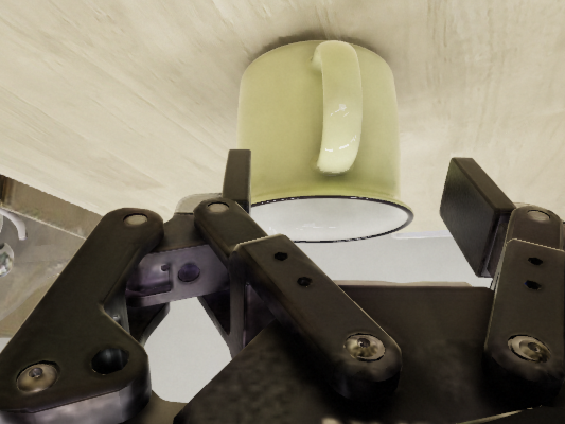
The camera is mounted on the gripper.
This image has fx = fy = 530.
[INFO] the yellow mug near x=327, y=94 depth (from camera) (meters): 0.212
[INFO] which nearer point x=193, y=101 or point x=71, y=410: point x=71, y=410
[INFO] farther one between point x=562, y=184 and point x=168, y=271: point x=562, y=184
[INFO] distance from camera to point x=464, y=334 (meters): 0.093
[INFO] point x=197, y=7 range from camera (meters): 0.242
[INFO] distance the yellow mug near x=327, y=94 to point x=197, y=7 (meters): 0.079
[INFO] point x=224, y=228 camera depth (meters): 0.118
